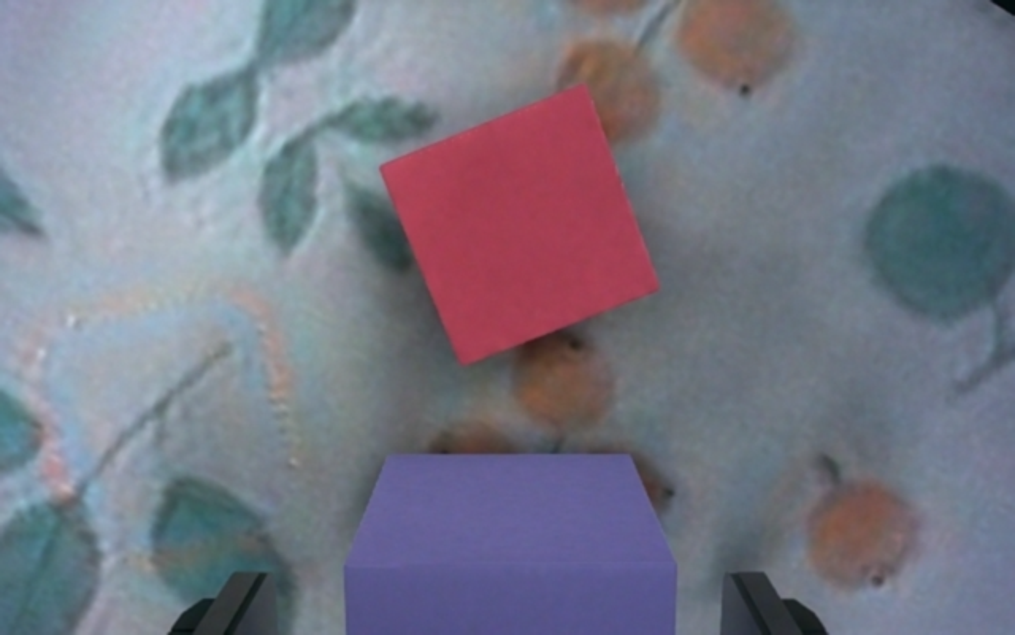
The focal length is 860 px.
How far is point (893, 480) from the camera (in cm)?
18.0
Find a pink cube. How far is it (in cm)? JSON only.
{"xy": [498, 273], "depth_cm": 13.7}
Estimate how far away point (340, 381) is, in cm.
17.7
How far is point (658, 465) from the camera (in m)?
0.180
